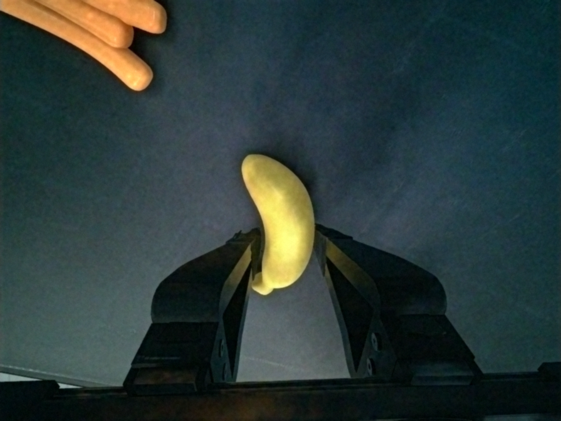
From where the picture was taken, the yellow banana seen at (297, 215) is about 12.2 centimetres away.
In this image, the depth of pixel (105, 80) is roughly 11.6 centimetres.
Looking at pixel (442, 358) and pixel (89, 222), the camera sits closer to pixel (442, 358).
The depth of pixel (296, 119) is 12.8 centimetres.
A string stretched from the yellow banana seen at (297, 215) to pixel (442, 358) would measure 7.7 centimetres.
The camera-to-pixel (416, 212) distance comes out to 15.9 centimetres.
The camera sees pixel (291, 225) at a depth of 12.3 centimetres.
